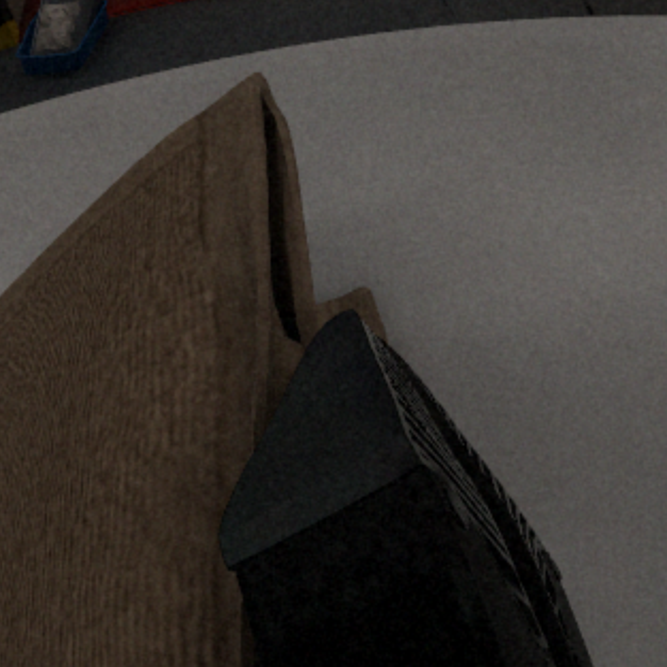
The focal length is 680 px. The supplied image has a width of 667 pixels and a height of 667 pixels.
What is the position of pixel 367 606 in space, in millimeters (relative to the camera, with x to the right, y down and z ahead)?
(4, 28, 67)

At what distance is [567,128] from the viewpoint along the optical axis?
0.351 m

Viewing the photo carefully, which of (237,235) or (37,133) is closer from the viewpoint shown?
(237,235)

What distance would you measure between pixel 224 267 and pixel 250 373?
2.5cm

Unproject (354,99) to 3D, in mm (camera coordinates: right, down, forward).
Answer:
(15, -130, 365)

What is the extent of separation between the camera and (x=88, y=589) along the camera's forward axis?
10.8cm

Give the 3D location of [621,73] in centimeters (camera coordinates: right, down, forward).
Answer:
(18.5, -16.0, 37.9)

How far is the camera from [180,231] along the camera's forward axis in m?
0.146

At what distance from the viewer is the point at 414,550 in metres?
0.067

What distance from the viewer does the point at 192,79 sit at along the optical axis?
0.380m

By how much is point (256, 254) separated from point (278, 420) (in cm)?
4.1

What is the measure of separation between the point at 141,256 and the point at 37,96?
5.805ft

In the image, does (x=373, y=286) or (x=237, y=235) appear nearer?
(x=237, y=235)

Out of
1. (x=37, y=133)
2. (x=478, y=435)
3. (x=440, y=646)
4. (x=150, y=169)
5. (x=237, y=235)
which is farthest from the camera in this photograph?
(x=37, y=133)

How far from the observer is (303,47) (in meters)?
0.392

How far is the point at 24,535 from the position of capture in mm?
131

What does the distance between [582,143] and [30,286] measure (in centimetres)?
29.0

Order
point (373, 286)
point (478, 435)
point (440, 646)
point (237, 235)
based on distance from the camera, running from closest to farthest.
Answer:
point (440, 646), point (237, 235), point (478, 435), point (373, 286)

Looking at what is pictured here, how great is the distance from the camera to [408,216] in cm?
31.9

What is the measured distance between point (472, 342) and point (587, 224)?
94mm

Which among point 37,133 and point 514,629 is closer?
point 514,629

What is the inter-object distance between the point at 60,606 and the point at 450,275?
229 millimetres

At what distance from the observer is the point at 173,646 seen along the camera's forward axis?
0.098m
